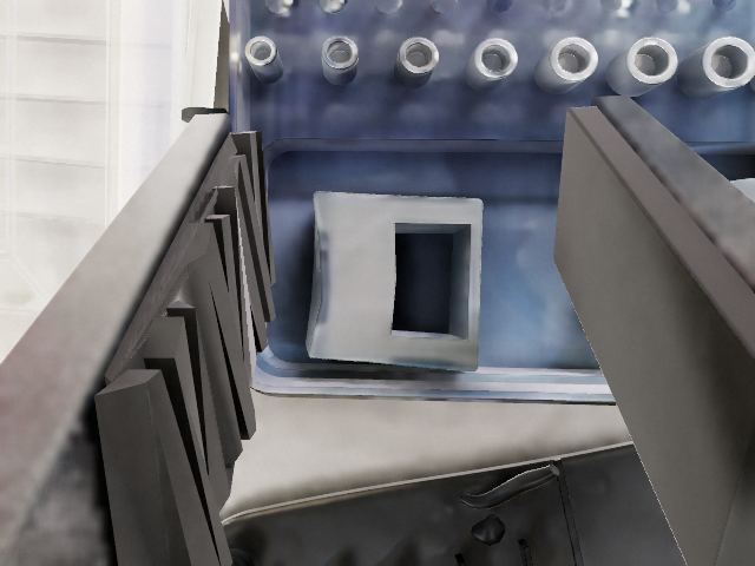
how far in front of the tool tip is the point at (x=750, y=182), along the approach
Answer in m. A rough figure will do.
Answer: 0.02 m
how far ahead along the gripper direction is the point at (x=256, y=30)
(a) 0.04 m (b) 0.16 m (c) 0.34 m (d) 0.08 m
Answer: (a)
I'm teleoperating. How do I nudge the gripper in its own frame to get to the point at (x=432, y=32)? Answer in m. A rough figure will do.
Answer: right 0.00 m; up 0.01 m; forward 0.04 m
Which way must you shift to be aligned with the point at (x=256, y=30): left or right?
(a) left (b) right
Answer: (a)
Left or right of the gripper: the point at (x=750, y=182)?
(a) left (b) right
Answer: (b)
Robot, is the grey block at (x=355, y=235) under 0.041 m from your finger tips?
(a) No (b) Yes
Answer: (b)
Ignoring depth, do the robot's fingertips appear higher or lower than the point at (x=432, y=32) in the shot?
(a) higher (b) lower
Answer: (b)
